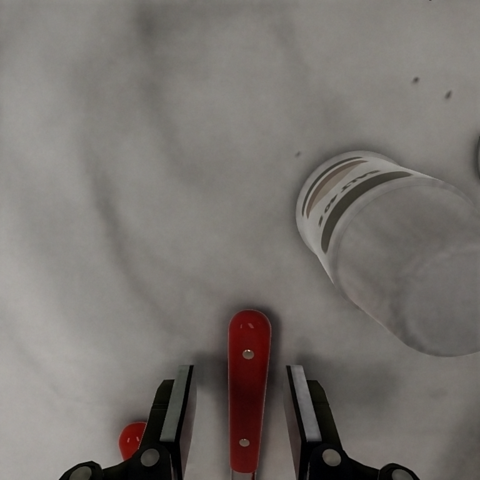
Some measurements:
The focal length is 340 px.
In the image from the wrist camera, what shift lines the gripper up on the point at 286,432? Use a full sentence.
You point straight at the point at 286,432 after moving 2.3 cm to the right and 3.8 cm down.
Please state the horizontal and vertical adjustment that aligns the gripper's axis with the point at 69,315. Use a full sentence.
To line the gripper up with the point at 69,315, it should move 7.3 cm to the left and 2.7 cm up.
you need to point at the point at 179,332 - up or down in your camera picture? Use a full sentence.
To point right at the point at 179,332, the image-frame shift for the gripper is up.
What depth does the camera see the point at 69,315 at? Use a full sentence.
From the viewpoint of this photo, the point at 69,315 is 14.5 cm away.
how far left or right do the fingers have to go to be in line with the point at 179,332
Use a full sentence.
The off-center distance of the point at 179,332 from the gripper centerline is 2.6 cm to the left.
